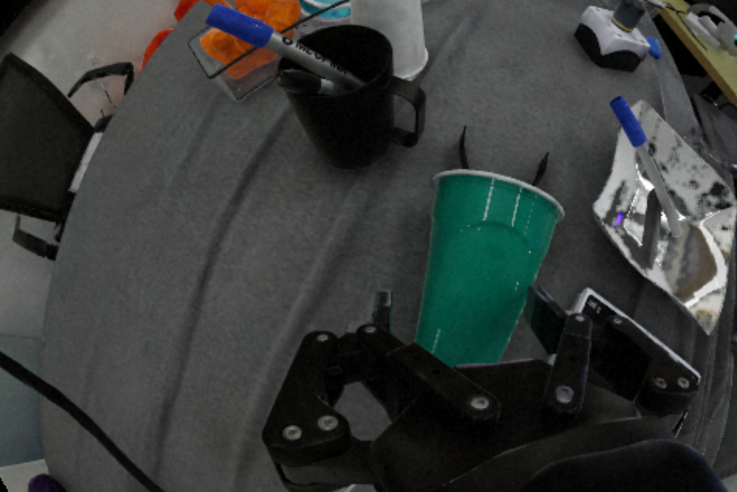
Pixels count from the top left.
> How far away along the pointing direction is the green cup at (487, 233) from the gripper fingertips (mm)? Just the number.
10
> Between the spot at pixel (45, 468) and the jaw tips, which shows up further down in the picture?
the spot at pixel (45, 468)
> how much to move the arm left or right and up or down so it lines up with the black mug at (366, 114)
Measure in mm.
57 left / 108 up
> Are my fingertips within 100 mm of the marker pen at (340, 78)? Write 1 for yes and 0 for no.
0
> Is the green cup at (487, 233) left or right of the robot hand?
right
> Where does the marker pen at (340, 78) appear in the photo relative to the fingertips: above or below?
above
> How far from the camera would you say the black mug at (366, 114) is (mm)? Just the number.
201
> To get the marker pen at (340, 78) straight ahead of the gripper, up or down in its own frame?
up
